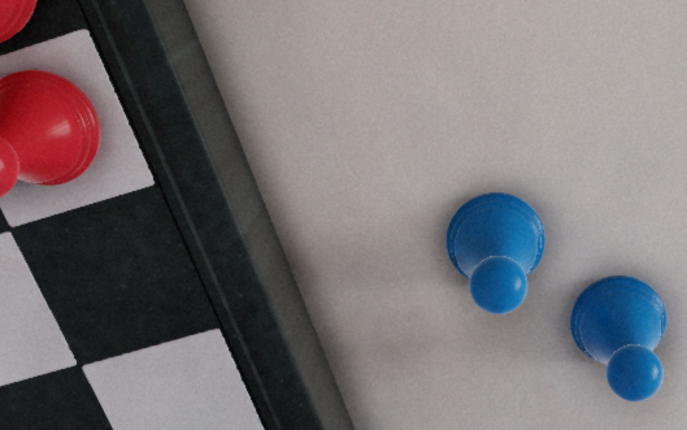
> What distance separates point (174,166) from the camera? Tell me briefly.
0.134 metres, roughly.
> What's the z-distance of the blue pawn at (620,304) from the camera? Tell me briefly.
Looks like 0.144 metres.
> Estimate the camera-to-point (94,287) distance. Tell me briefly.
Point (94,287) sits about 0.141 metres away.
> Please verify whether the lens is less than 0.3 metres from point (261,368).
yep
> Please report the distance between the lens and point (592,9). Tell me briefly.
0.136 metres, roughly.
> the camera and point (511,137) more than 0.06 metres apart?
yep
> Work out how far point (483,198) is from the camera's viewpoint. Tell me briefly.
Its depth is about 0.145 metres.
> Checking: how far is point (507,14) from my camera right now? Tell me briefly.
Its depth is about 0.138 metres.
